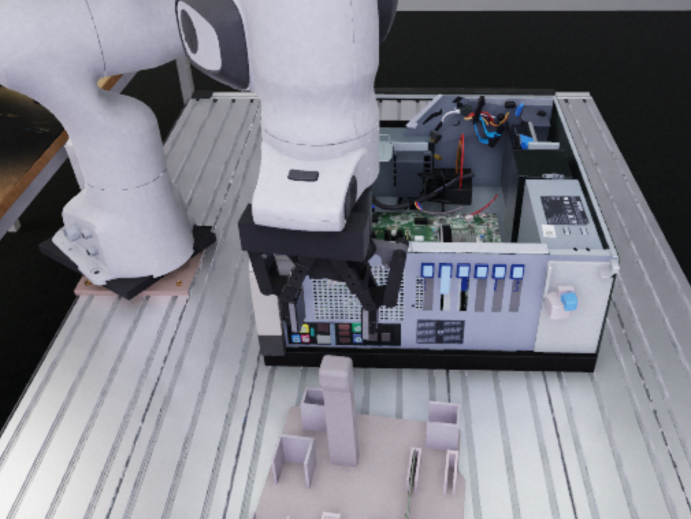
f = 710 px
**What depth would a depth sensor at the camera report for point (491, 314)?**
Roughly 83.4 cm.

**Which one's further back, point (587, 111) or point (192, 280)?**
Point (587, 111).

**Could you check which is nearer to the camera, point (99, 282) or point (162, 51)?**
Point (162, 51).

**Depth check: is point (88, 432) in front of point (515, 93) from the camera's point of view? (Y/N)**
Y.

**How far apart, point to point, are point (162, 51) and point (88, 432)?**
Roughly 46.4 cm.

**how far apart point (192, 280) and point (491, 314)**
Roughly 44.6 cm.

